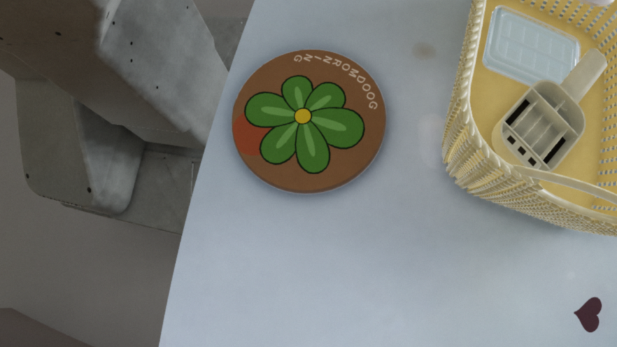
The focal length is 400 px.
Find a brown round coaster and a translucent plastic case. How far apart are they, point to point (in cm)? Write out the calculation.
Brown round coaster: pixel (278, 121), depth ~ 24.0 cm
Translucent plastic case: pixel (524, 41), depth ~ 23.0 cm
Difference across the image ~ 17.5 cm
Depth difference = 24.0 - 23.0 = 1.0 cm
Total distance = sqrt(difference across the image**2 + depth difference**2) = sqrt(17.5**2 + 1.0**2) = 17.5 cm
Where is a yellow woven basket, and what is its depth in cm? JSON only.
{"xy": [537, 194], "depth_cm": 15.6}
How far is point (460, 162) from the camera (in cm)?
17.8
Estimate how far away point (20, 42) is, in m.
0.333
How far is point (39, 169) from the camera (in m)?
0.644
